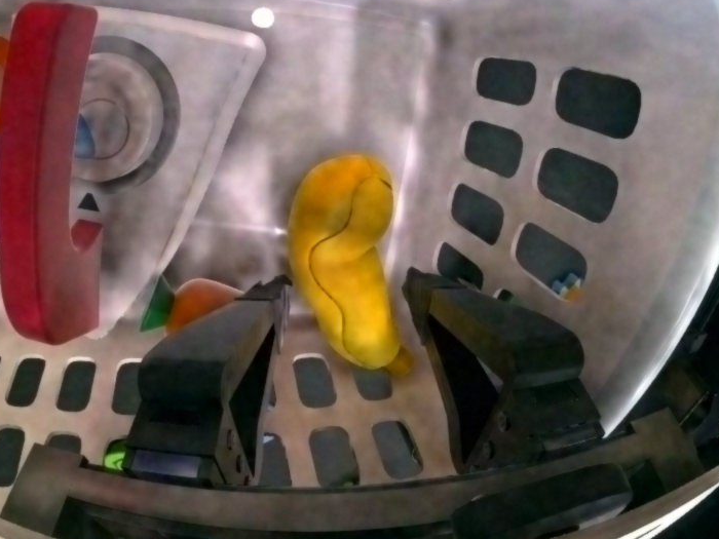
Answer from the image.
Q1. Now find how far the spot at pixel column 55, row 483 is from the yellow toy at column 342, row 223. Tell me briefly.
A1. roughly 102 mm

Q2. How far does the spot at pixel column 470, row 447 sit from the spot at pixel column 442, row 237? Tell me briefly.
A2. roughly 82 mm

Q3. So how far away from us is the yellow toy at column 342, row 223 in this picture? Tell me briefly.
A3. I'd say 114 mm.

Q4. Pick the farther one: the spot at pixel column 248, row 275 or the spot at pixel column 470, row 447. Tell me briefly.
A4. The spot at pixel column 248, row 275 is further away.

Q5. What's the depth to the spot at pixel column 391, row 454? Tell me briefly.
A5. 285 mm from the camera.

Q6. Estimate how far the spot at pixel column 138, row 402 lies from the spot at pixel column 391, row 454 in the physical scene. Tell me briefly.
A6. About 200 mm, straight-line.

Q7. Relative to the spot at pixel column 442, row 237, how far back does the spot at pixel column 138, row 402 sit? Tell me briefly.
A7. About 25 mm further away.

